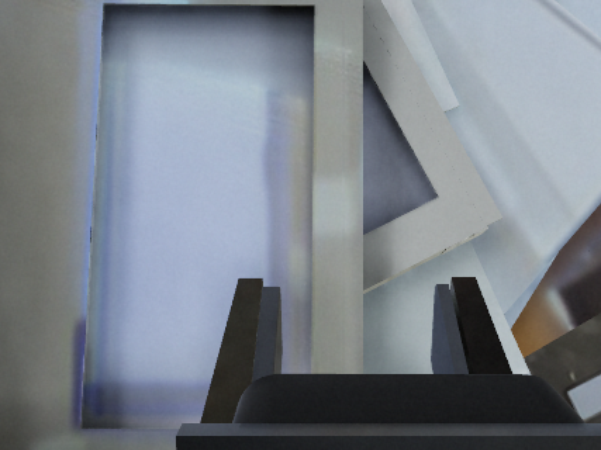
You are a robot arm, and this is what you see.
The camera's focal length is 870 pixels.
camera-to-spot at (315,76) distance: 8.5 inches
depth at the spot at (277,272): 8.7 inches
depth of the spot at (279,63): 9.1 inches
